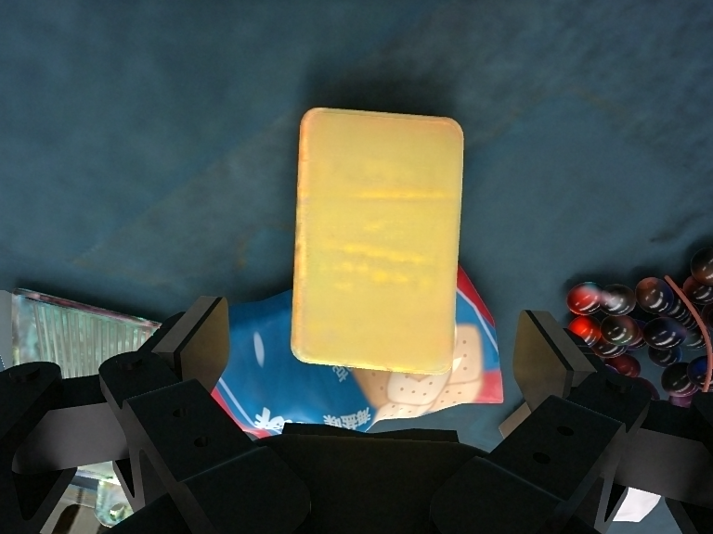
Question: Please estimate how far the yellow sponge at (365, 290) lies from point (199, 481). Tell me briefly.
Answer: About 6.1 inches apart.

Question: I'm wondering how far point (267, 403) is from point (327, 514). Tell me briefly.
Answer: Straight line: 7.9 inches.

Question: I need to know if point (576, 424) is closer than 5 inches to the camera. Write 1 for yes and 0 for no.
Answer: 1

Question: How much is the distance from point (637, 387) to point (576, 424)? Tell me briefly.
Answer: 1.2 inches

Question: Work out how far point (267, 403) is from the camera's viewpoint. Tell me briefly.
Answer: Approximately 10.4 inches.

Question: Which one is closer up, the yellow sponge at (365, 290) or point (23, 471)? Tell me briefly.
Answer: Point (23, 471), by the look of it.

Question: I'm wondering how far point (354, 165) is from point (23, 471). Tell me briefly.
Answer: Close to 6.0 inches.

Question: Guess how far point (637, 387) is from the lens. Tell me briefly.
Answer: 4.1 inches.

